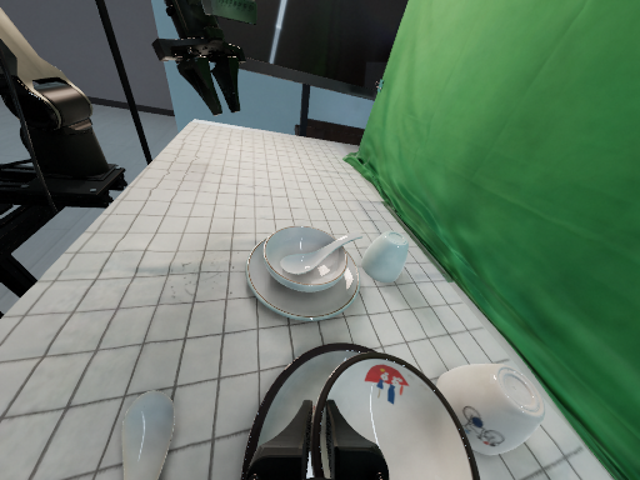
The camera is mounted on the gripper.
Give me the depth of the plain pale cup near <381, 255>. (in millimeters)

344

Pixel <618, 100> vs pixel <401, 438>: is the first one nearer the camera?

No

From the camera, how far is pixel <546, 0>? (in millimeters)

298

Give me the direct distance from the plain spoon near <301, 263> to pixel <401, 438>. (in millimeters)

228

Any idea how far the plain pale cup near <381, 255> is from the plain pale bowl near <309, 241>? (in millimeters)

124

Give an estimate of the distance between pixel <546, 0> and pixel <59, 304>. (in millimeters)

746

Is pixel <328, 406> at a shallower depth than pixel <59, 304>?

Yes

